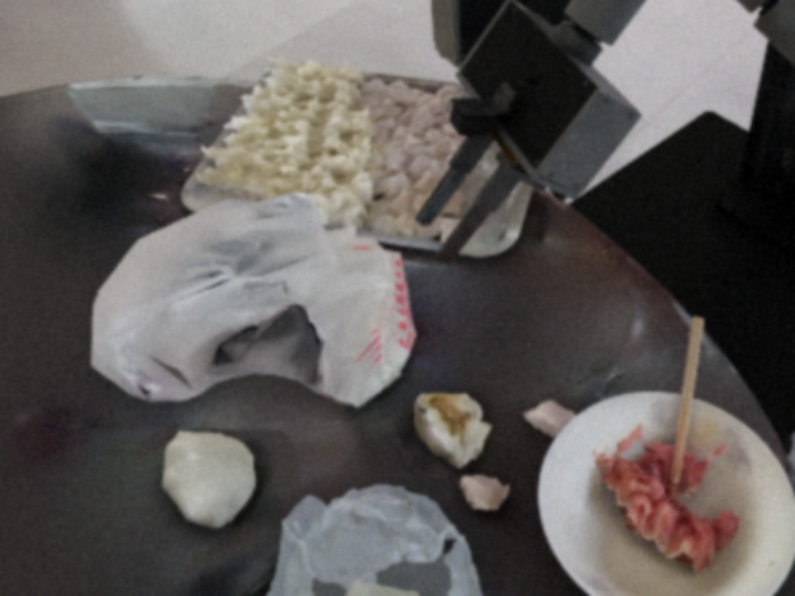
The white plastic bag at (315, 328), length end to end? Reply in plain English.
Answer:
Roughly 273 mm at its longest.
